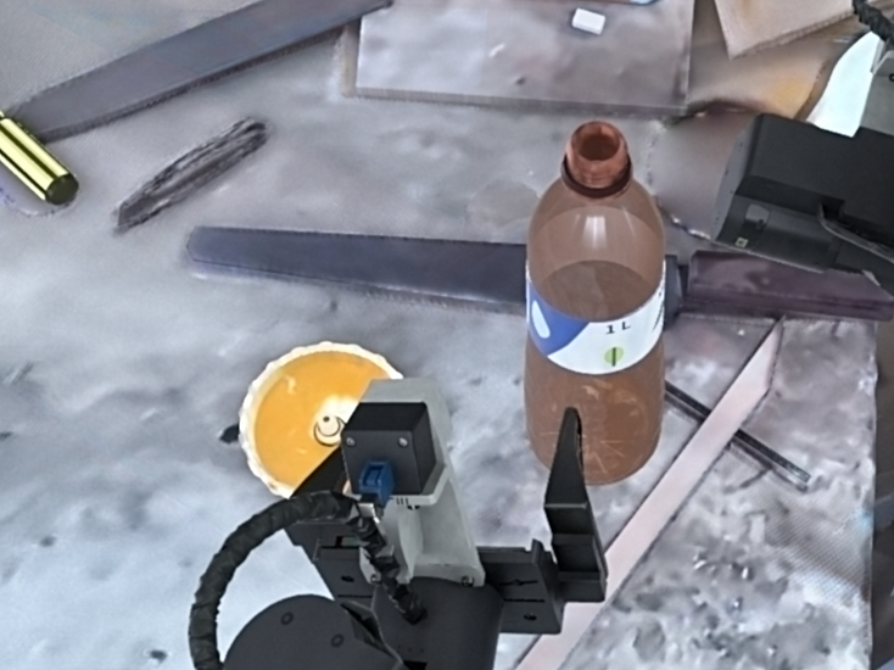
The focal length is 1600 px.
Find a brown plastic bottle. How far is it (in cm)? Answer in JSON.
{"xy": [601, 240], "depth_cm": 73.3}
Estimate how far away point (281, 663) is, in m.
0.589
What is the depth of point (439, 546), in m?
0.667
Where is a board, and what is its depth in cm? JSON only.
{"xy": [630, 48], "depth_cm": 104.5}
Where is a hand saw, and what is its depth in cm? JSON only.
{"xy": [496, 266], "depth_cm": 99.3}
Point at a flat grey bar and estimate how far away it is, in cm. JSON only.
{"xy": [274, 31], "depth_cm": 104.3}
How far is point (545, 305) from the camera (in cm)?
77.9
